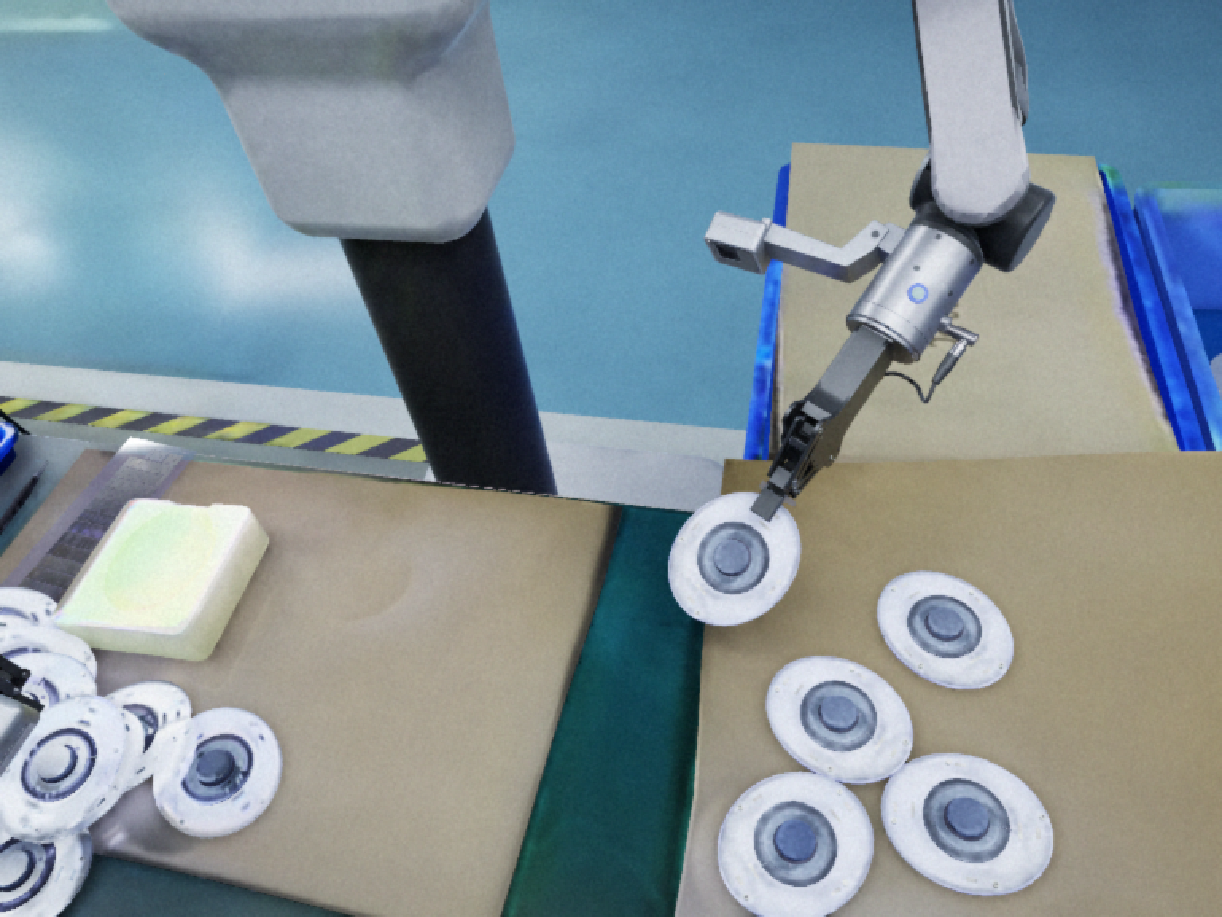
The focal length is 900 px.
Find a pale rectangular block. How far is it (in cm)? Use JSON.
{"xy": [148, 561], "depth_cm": 73.6}
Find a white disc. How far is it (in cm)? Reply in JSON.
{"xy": [737, 561], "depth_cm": 61.1}
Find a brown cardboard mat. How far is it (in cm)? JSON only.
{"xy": [382, 620], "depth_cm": 69.9}
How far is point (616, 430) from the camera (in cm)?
178.0
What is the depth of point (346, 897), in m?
0.566
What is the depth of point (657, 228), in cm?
221.0
